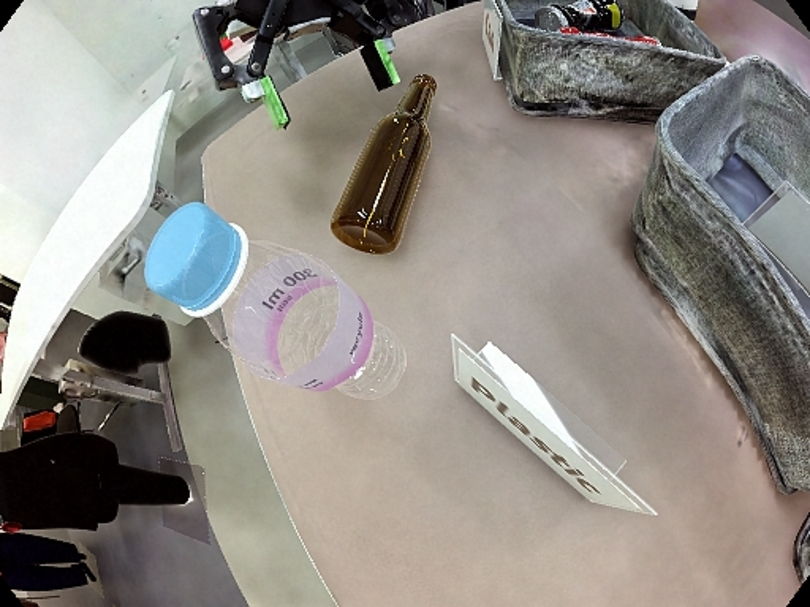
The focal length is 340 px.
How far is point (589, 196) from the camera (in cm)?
23.0
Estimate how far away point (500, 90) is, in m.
0.297
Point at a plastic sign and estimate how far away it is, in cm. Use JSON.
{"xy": [537, 416], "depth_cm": 12.6}
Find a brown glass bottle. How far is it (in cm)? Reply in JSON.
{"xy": [396, 174], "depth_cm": 22.6}
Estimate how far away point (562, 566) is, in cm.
14.8
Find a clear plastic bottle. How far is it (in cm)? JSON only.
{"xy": [331, 345], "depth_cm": 12.1}
